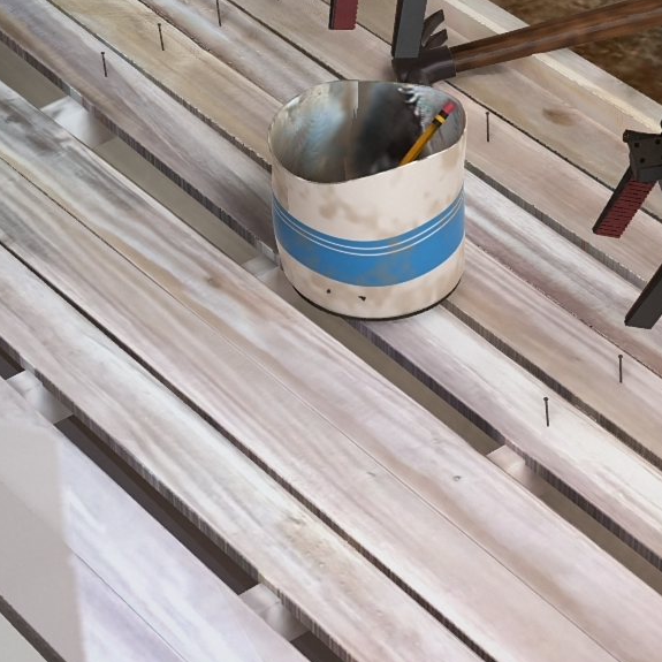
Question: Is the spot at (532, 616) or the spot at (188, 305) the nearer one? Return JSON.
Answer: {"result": "spot at (532, 616)"}

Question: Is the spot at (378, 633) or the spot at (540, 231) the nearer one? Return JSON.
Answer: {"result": "spot at (378, 633)"}

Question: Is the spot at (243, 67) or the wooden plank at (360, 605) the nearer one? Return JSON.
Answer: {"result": "wooden plank at (360, 605)"}

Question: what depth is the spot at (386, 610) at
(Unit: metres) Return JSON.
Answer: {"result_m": 1.79}

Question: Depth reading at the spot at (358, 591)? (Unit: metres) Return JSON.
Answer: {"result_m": 1.80}

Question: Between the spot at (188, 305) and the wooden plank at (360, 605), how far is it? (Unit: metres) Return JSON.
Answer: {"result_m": 0.38}

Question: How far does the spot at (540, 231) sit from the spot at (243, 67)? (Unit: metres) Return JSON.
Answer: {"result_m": 0.38}

